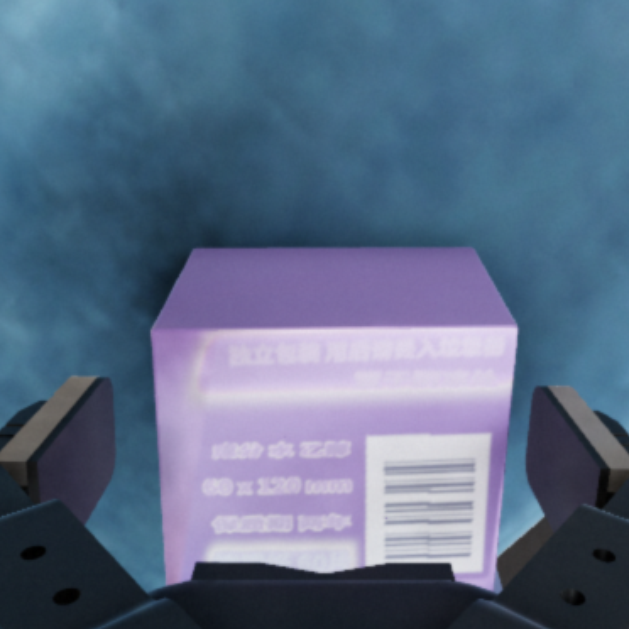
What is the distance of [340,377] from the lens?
0.436 ft

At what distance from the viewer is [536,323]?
17.6cm

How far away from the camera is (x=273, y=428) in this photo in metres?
0.14

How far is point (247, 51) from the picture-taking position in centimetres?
15.0

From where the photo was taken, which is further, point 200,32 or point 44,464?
point 200,32

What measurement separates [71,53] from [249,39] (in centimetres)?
3.7

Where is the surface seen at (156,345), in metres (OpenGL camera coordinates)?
(-0.028, -0.005, -0.131)

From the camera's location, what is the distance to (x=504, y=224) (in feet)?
0.54

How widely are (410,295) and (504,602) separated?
0.08 m

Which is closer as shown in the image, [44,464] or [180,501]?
[44,464]

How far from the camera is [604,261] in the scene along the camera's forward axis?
0.553ft

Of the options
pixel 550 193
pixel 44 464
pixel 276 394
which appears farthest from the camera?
pixel 550 193

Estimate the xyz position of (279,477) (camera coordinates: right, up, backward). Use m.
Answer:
(-0.006, -0.032, -0.142)

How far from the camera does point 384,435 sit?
0.14m

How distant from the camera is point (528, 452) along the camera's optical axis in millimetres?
148

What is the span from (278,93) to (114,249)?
0.173 ft

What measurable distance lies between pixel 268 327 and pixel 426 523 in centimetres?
5.4

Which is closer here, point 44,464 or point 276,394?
point 44,464

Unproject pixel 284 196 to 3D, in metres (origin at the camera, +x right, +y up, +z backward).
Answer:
(-0.006, 0.027, -0.164)

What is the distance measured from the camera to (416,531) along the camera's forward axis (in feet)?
0.48

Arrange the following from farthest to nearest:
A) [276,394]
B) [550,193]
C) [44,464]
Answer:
[550,193], [276,394], [44,464]

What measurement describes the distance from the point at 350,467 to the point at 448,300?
0.04 metres

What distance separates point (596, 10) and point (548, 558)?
0.388 ft
